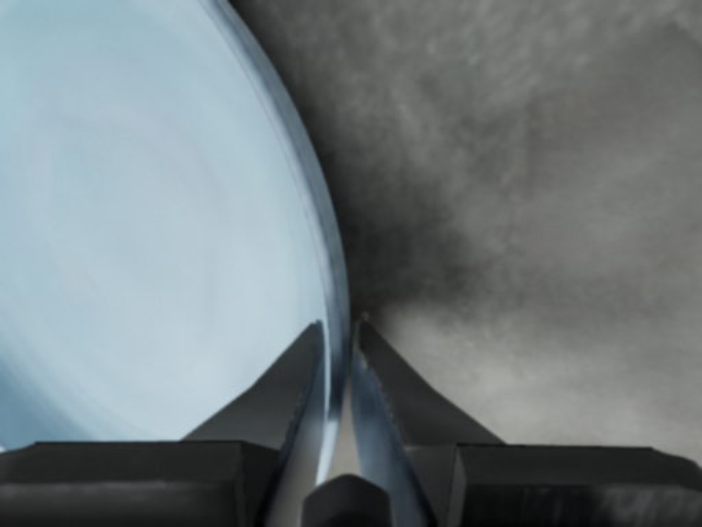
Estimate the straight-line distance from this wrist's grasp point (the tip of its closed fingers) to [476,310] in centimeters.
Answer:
3.2

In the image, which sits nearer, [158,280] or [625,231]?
[625,231]

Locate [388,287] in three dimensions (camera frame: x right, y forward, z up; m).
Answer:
(0.009, 0.141, -0.006)

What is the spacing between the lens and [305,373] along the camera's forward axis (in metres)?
0.10

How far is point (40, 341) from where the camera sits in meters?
0.23

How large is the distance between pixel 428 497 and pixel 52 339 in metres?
0.19

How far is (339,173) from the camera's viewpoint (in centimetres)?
13.7

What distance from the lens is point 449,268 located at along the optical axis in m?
0.13

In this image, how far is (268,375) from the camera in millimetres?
103

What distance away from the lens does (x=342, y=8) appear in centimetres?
12.3

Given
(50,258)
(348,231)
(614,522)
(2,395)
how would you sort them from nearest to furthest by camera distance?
(614,522) → (348,231) → (50,258) → (2,395)

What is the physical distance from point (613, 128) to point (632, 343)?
1.66 inches

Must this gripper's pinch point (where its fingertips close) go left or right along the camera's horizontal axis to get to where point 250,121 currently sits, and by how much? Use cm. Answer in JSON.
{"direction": "left", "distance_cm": 2.1}

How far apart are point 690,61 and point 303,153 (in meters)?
0.07

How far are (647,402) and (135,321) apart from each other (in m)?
0.15

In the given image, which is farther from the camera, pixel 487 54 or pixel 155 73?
pixel 155 73

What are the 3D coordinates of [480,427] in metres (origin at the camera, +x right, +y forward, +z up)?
(0.019, 0.087, -0.024)

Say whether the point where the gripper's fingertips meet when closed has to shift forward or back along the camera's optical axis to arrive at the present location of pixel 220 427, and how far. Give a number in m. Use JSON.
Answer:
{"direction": "back", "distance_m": 0.052}

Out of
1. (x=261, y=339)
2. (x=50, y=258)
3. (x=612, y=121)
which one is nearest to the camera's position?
(x=612, y=121)

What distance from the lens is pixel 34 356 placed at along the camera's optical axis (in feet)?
0.75

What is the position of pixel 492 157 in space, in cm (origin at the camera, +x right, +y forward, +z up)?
(2.8, 11.8, 2.1)

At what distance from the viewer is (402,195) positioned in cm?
13.1

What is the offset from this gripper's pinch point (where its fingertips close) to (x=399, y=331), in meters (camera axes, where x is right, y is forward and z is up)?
(0.015, 0.007, 0.001)

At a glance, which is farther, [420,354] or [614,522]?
[420,354]

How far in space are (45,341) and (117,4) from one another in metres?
0.13

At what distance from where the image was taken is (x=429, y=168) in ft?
0.41
